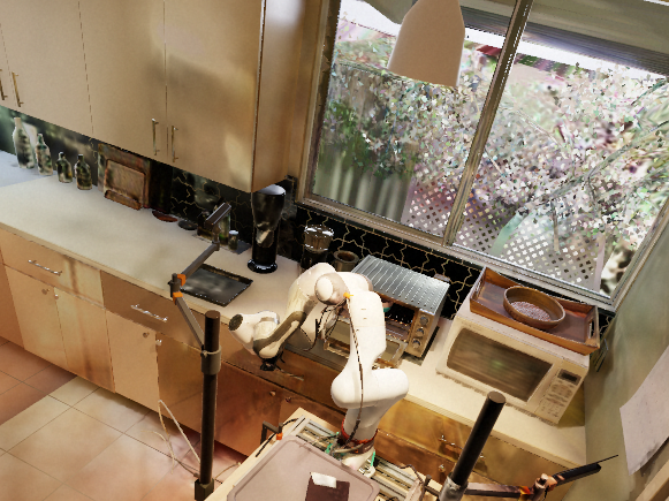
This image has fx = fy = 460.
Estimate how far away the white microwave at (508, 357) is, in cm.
169.6
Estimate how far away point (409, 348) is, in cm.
198.2
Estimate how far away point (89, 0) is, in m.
1.910
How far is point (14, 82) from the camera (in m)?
2.209
